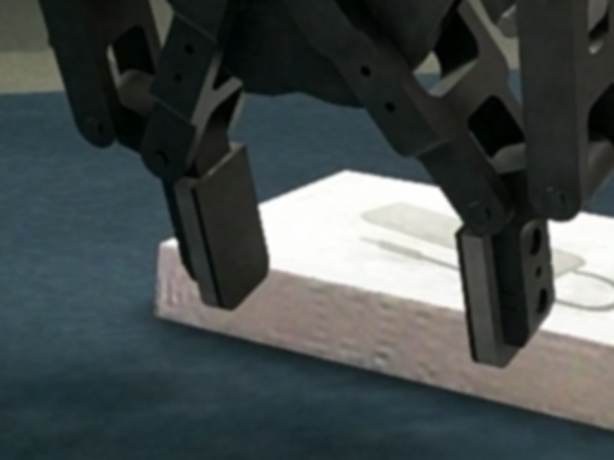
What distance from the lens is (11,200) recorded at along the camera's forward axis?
25.12 inches

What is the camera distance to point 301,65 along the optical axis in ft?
1.277

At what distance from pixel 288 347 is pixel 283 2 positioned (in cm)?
13.8

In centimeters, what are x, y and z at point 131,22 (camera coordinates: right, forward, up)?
(-4.2, 43.0, 4.9)

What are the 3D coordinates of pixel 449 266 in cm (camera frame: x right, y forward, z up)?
(4.0, 49.7, -1.0)

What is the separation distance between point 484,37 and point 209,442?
0.390 ft

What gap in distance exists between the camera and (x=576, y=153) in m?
0.361

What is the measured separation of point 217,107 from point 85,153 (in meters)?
0.279

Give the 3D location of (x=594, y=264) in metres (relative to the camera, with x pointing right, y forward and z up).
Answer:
(0.080, 0.501, -0.010)

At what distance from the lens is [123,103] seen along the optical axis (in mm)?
432

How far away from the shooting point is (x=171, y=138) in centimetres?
42.1

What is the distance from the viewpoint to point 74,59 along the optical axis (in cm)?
42.4

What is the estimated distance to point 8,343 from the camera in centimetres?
49.7

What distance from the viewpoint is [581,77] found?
0.355m

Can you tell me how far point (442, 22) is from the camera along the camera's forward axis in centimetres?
38.3

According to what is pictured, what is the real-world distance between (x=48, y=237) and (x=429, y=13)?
25.9 cm
